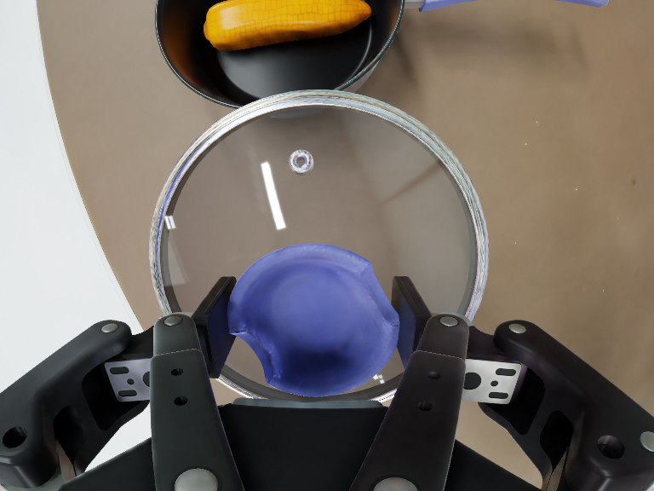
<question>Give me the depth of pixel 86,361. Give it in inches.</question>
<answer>It's roughly 2.5 inches from the lens.</answer>
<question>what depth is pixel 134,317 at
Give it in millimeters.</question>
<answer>336 millimeters, roughly.</answer>
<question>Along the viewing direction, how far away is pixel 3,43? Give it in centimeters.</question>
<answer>24.2 centimeters, roughly.</answer>
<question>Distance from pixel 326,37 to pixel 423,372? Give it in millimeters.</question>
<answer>~280 millimeters</answer>
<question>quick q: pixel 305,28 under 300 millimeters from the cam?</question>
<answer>yes</answer>
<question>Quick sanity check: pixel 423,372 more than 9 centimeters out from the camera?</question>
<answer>no</answer>
